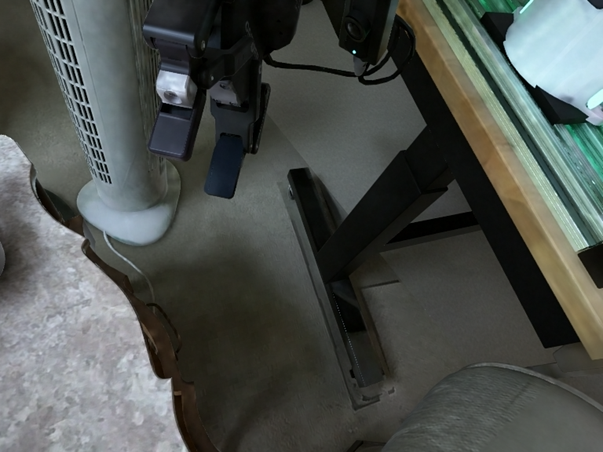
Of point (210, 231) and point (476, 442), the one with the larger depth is point (210, 231).
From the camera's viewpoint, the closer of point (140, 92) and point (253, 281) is point (140, 92).
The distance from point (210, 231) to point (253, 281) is 186 mm.
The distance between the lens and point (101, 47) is 547 mm.
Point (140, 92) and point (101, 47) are 106 mm apart.
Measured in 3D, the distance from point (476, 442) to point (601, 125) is 381 mm.
